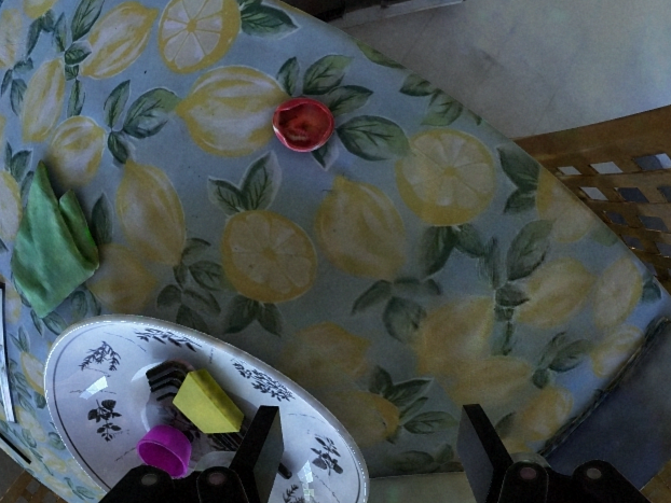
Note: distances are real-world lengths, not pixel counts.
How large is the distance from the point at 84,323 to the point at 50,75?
0.785 ft

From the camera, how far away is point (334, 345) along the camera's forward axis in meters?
0.29

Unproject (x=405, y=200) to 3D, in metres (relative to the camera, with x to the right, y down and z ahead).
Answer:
(0.052, -0.038, 0.255)

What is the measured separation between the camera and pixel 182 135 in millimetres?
247

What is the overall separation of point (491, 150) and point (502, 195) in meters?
0.04

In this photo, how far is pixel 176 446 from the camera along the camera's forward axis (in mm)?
294

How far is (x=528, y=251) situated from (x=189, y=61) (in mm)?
315

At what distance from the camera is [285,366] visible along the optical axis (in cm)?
30.0

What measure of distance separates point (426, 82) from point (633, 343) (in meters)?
0.36

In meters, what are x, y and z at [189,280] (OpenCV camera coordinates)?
(-0.125, 0.025, 0.281)

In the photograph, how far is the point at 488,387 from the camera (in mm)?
301

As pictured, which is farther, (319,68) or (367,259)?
(367,259)

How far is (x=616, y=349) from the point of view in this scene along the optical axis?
0.29 meters

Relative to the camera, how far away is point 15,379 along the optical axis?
13.53 inches

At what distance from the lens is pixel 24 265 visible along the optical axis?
27.6 centimetres

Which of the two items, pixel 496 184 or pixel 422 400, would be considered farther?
pixel 422 400

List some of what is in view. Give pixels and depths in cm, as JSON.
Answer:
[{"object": "green cloth", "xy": [49, 234], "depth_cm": 25.3}]

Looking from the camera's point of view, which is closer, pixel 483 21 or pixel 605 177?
pixel 605 177
